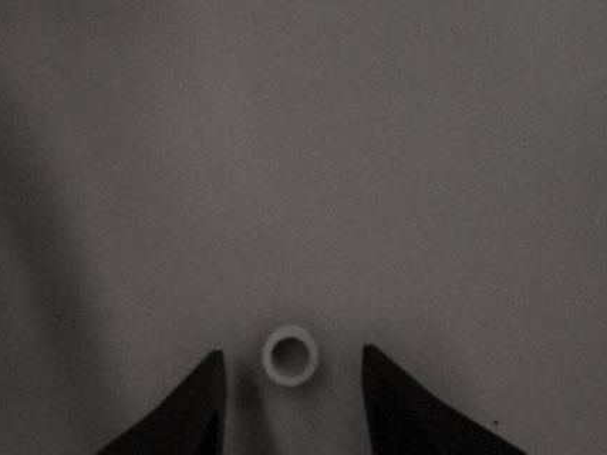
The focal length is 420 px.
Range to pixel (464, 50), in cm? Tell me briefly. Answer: 14.6 cm.
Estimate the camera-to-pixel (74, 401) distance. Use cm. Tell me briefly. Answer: Maybe 12.9 cm.
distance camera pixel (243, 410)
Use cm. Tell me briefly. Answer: That's 13.1 cm.
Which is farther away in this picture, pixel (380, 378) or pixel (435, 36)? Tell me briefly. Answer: I think pixel (435, 36).
